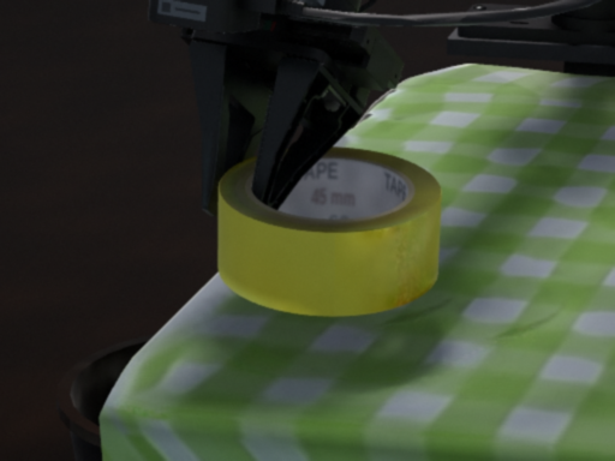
the yellow tape roll at pixel (316, 259) distance to camera (centimeters): 102.4
depth gap point (608, 51) vs point (351, 39) (centimeters): 54.7
point (354, 204) z distance from camera (centimeters): 111.0
depth reading for point (369, 280) (centimeters): 103.1
distance from camera to point (293, 155) (centimeters): 109.0
estimated depth of point (350, 225) (centimeters): 102.7
point (290, 285) distance to camera (centimeters): 103.2
straight-line distance the yellow tape roll at pixel (316, 259) to point (351, 39) (centimeters): 10.8
